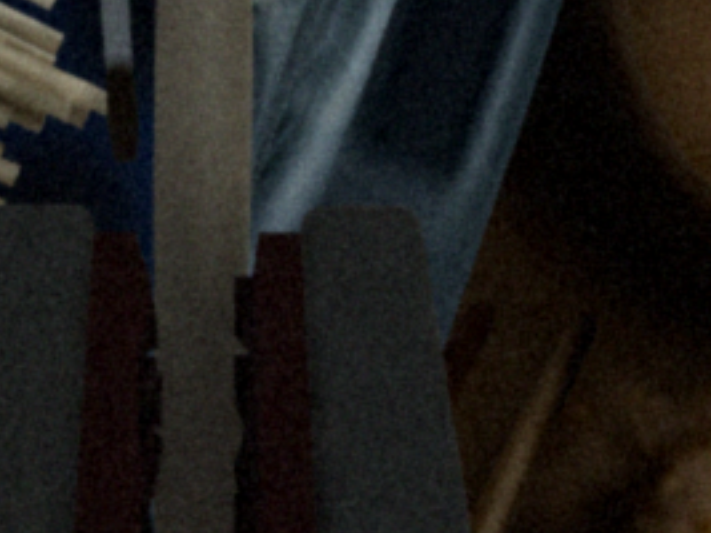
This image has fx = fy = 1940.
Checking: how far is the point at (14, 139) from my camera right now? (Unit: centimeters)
27.4 cm
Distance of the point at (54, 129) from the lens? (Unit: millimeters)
276 mm
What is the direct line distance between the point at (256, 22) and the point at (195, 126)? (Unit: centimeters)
19.1 cm
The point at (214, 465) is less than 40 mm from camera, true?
no
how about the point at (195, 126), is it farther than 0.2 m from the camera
no
